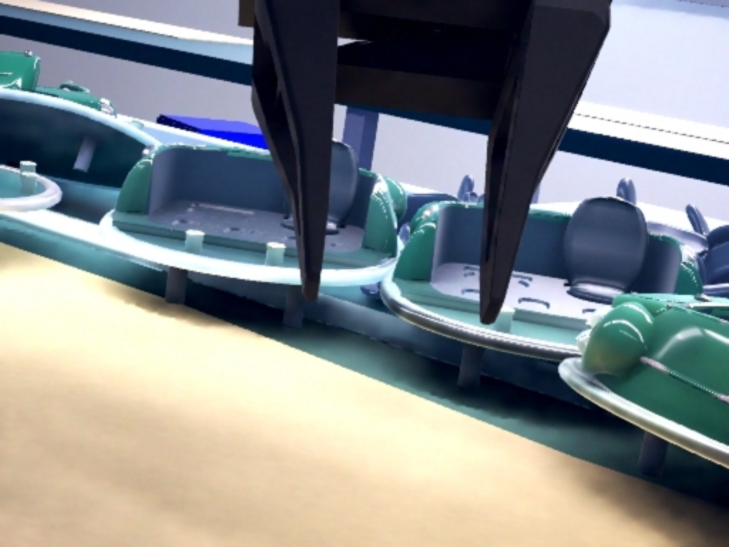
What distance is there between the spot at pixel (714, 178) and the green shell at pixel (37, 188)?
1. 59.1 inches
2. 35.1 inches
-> 1. 59.1 inches
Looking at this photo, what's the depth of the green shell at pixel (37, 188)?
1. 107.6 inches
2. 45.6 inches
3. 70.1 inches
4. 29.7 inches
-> 4. 29.7 inches
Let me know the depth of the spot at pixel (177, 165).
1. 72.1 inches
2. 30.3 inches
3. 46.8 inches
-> 2. 30.3 inches
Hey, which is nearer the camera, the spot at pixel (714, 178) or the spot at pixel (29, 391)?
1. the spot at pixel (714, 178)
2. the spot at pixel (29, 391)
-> 2. the spot at pixel (29, 391)
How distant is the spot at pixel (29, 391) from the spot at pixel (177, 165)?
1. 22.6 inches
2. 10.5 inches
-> 2. 10.5 inches
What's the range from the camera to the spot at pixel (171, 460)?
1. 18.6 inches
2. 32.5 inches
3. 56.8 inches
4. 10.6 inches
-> 1. 18.6 inches
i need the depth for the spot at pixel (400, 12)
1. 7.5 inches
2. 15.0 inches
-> 2. 15.0 inches
